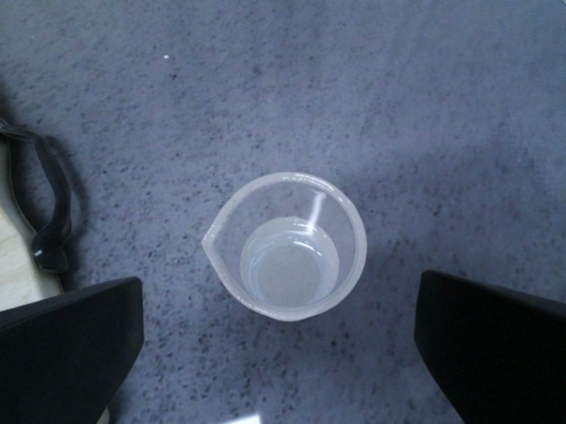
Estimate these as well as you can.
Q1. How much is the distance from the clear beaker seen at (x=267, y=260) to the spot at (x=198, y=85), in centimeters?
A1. It comes to 14.8cm.

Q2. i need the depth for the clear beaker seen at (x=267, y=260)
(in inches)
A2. About 4.8in from the camera.

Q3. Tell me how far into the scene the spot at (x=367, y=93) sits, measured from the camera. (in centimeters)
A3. Depth: 19.7cm.

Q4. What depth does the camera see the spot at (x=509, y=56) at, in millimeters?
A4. 210mm.

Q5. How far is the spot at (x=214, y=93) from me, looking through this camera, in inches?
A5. About 7.8in from the camera.

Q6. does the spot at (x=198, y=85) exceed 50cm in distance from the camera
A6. no

